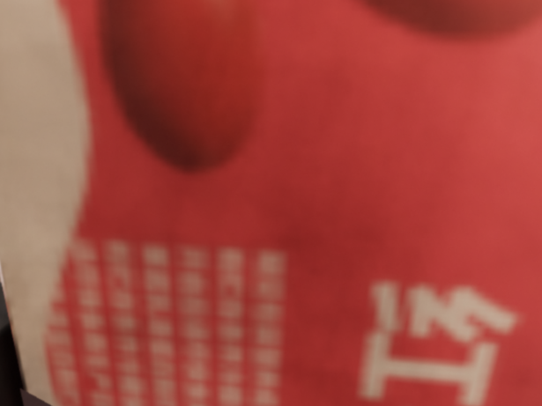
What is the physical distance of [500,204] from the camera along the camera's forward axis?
4.2cm

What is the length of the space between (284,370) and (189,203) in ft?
0.070

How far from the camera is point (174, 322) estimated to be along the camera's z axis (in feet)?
0.161

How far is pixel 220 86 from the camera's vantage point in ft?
0.128

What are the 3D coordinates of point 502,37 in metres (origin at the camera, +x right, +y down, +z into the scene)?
(0.018, -0.013, 0.037)

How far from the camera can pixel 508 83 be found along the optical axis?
0.038 meters

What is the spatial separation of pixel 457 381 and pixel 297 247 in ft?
0.073

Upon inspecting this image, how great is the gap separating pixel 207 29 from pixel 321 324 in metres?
0.031

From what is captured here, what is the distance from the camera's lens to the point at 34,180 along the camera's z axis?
0.142 feet

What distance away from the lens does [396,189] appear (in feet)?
0.138

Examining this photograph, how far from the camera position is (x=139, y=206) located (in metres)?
0.044

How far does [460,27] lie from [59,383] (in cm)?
5.6

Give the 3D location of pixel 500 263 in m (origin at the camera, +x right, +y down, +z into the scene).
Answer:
(0.021, 0.005, 0.044)

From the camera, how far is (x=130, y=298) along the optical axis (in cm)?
4.8

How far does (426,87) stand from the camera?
1.51 inches

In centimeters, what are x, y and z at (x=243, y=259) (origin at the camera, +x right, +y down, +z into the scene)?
(-0.3, 0.5, 4.6)

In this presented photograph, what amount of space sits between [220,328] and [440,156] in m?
0.028
